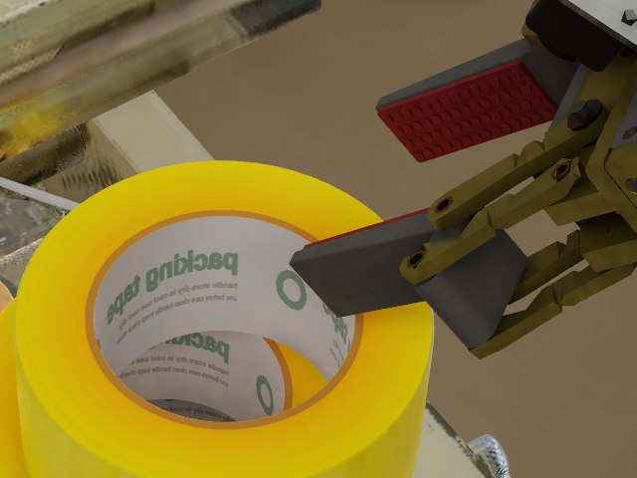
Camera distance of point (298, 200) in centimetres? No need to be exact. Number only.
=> 70
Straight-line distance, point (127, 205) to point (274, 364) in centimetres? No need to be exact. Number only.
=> 8
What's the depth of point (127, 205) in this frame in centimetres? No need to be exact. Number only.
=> 69
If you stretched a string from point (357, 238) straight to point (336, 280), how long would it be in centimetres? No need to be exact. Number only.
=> 2
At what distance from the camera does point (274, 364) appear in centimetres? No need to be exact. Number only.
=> 73
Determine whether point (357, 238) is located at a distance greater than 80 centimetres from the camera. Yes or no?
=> no
